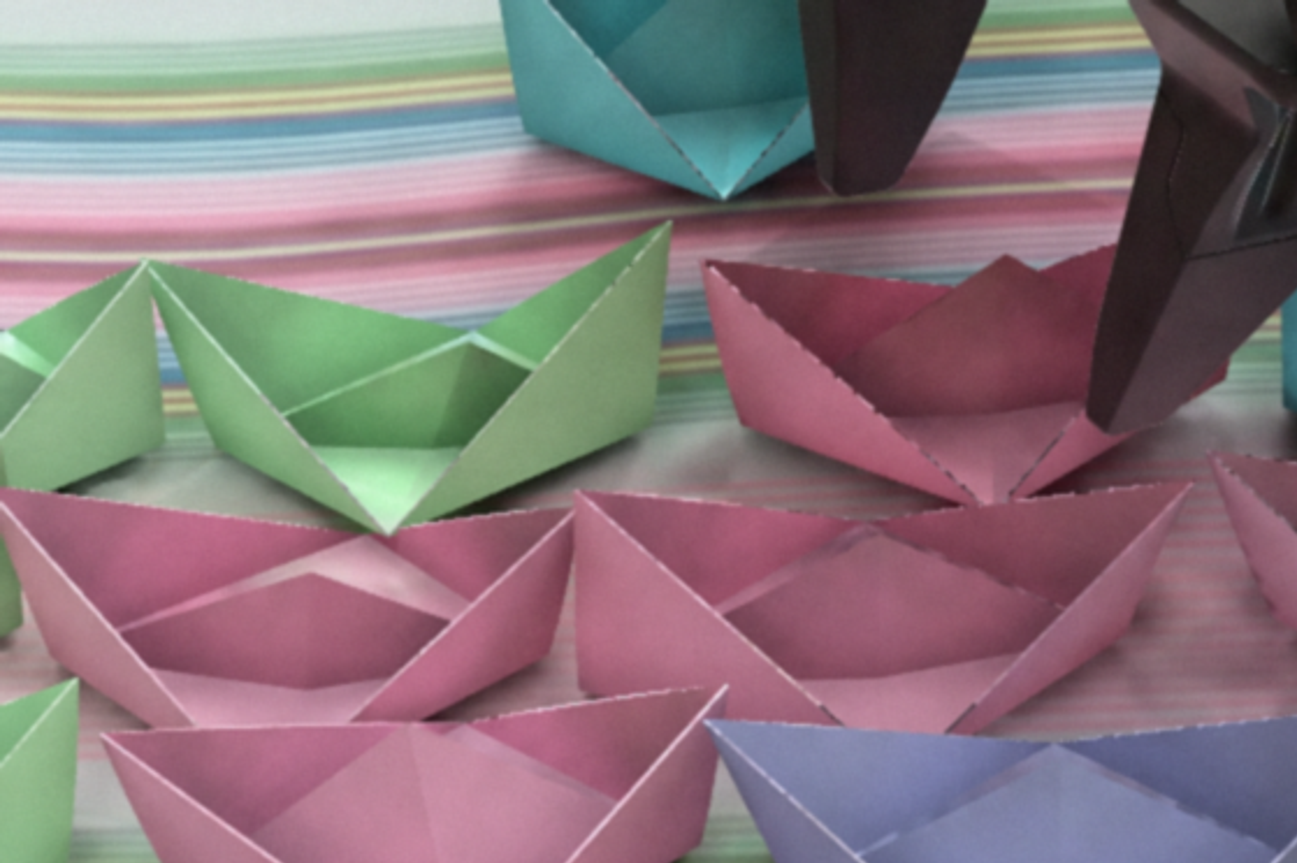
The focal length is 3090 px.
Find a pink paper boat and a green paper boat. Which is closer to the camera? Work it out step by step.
Pink paper boat: at (344, 847), depth ≈ 33.7 cm
Green paper boat: at (400, 383), depth ≈ 39.8 cm
Depths: 33.7 < 39.8
Answer: pink paper boat
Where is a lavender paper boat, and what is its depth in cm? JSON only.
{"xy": [1256, 789], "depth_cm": 33.5}
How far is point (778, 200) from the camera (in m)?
0.44
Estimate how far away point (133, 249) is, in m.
0.45
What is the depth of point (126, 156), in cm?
46.7
